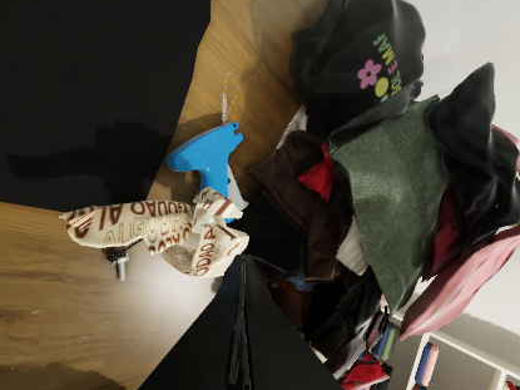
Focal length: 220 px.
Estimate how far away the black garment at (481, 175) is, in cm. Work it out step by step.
Real size ≈ 18.1 cm
Endpoints: (462, 81), (493, 235)
Size in the image = sqrt((493 - 462)^2 + (235 - 81)^2) = 157 px
Depth = focal length * real size / size in the image = 220 * 18.1 / 157 = 25.4 cm
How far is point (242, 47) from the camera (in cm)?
29.2
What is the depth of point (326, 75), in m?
0.280
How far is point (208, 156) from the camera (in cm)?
26.4
